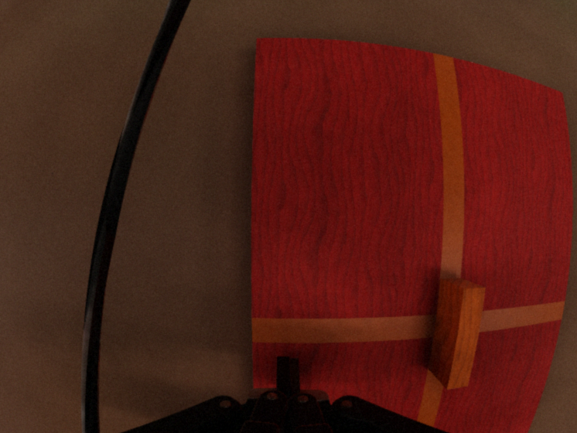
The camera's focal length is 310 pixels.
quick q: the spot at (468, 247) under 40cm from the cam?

Yes.

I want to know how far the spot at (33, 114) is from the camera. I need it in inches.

~6.9in.

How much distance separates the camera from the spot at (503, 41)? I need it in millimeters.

~178mm.

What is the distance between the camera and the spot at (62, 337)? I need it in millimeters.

~176mm.

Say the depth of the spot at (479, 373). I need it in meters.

~0.158m.

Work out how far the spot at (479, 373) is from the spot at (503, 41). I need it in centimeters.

~24.5cm.

